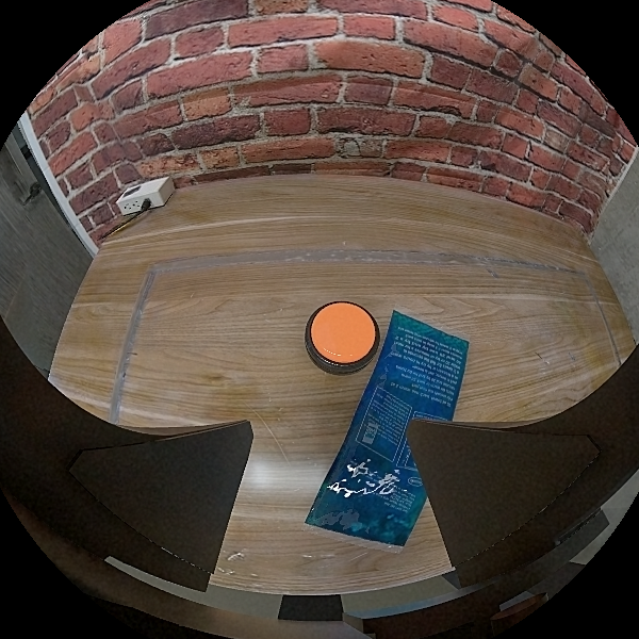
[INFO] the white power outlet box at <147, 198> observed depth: 42.9 cm.
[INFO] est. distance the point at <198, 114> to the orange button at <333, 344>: 46.7 cm.
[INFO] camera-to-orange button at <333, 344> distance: 26.8 cm.
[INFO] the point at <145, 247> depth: 39.5 cm.
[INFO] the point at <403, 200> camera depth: 46.3 cm.
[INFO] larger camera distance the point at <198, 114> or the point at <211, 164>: The point at <211, 164>.
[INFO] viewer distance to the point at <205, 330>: 31.3 cm.
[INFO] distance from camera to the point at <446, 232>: 42.0 cm.
